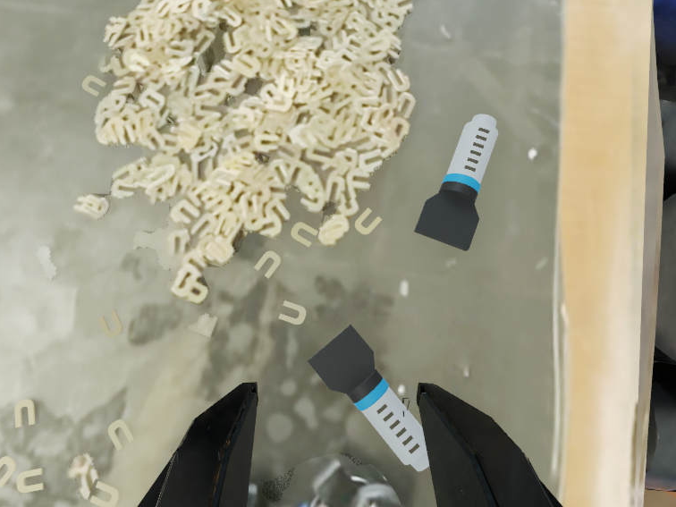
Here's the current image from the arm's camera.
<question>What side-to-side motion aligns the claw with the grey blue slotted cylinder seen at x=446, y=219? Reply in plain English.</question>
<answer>To line the gripper up with the grey blue slotted cylinder seen at x=446, y=219, it needs to move 51 millimetres right.</answer>
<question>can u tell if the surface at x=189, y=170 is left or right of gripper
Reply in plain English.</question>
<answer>To line up with the surface at x=189, y=170, the gripper must shift left.</answer>
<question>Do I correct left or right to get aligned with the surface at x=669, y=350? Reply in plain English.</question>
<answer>Measured against the claw, the surface at x=669, y=350 lies right.</answer>
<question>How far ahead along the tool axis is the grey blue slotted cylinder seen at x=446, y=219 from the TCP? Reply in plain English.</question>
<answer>The approach-axis offset between the TCP and the grey blue slotted cylinder seen at x=446, y=219 is 92 millimetres.</answer>
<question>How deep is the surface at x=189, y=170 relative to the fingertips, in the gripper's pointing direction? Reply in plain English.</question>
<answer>Projected onto the approach axis, the distance from the fingertips to the surface at x=189, y=170 comes to 115 millimetres.</answer>
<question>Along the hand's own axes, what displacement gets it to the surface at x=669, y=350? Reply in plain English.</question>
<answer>In the end effector's frame, the offset from the fingertips to the surface at x=669, y=350 is 248 millimetres right, 123 millimetres down and 168 millimetres forward.</answer>
